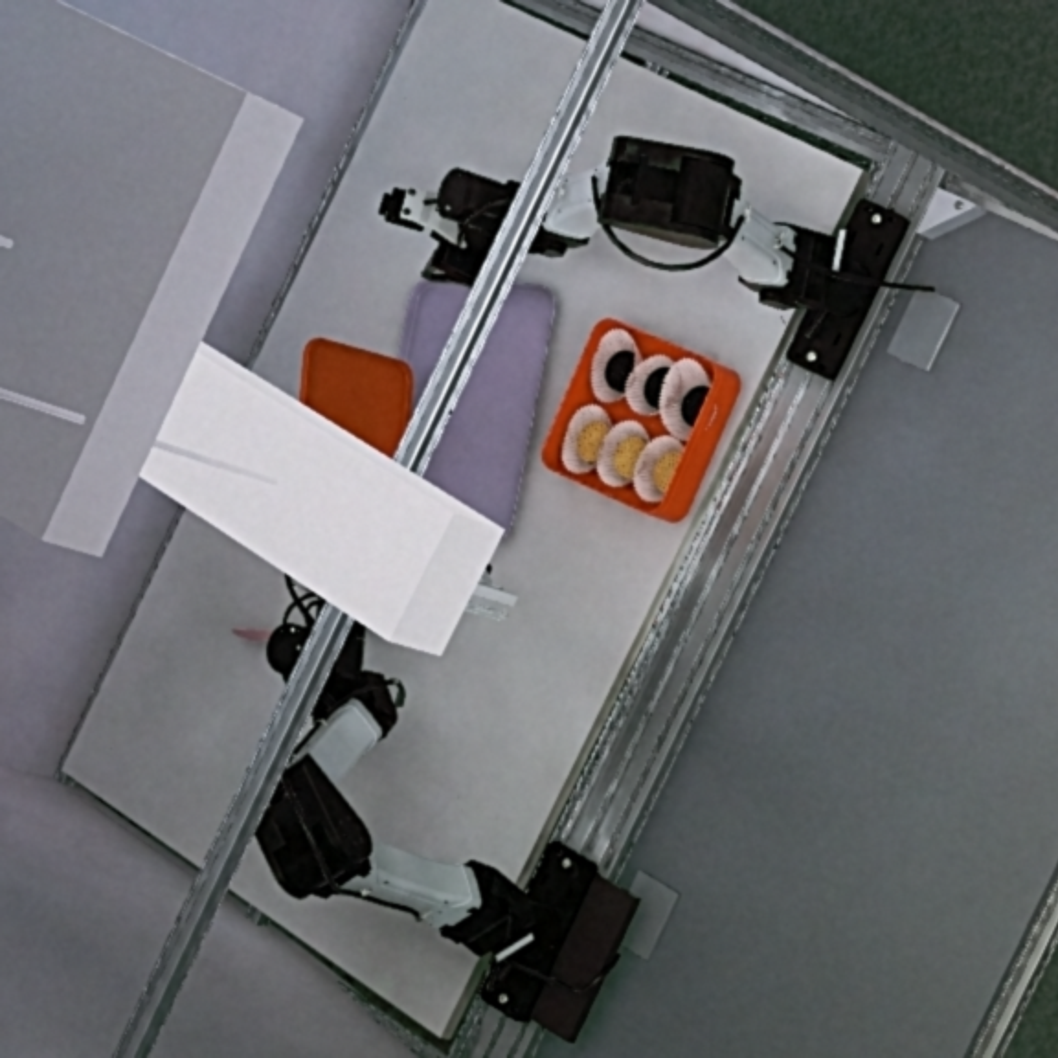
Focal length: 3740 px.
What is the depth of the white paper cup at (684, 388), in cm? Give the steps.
True span ≈ 8.3 cm
Endpoints: (667, 429), (696, 362)
Span in the image = √((696 − 667)² + (429 − 362)²) = 73 px
Depth = focal length × true span ÷ span in the image = 3740 × 8.3 ÷ 73 = 425.2 cm
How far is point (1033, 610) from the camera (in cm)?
399.1
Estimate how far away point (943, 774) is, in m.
4.012
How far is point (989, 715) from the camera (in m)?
3.995
